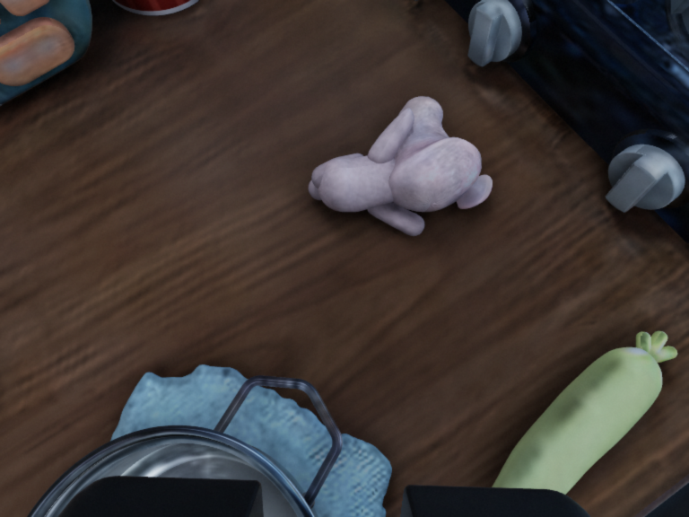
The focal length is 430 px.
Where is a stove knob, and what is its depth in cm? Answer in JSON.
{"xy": [658, 181], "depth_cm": 16.8}
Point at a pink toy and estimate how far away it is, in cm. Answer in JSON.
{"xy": [416, 156], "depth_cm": 16.8}
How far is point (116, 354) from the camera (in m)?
0.178
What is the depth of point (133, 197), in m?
0.198
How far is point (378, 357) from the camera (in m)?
0.175
